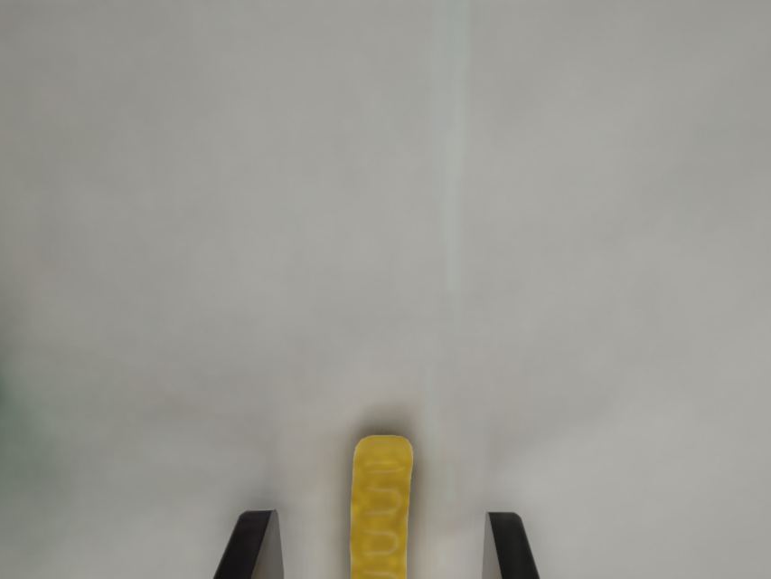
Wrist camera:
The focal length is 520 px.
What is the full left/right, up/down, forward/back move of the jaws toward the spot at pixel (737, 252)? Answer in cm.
right by 7.1 / up by 5.8 / forward by 1.4
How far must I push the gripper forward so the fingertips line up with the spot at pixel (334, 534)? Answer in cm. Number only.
1.0
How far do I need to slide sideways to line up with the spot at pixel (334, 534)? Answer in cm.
left by 1.1
